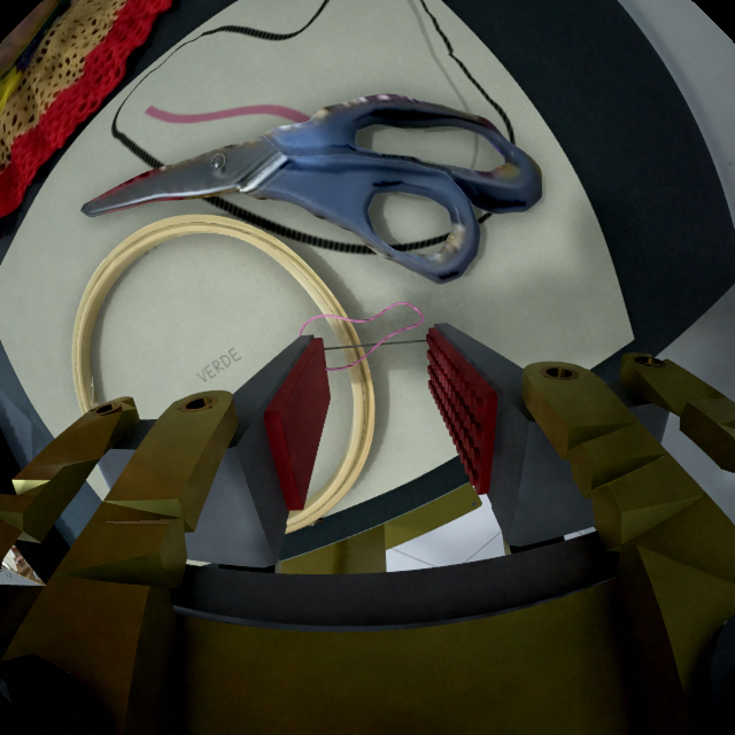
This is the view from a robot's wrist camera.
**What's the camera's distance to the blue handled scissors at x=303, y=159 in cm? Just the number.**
10.1

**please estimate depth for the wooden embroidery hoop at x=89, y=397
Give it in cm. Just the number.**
13.2

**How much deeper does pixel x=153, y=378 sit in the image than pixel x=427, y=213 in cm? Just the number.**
2.1

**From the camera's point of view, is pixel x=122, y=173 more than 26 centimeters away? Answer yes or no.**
No.

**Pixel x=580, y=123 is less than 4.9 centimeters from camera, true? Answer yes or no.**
No.

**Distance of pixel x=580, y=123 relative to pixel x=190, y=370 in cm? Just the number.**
20.9

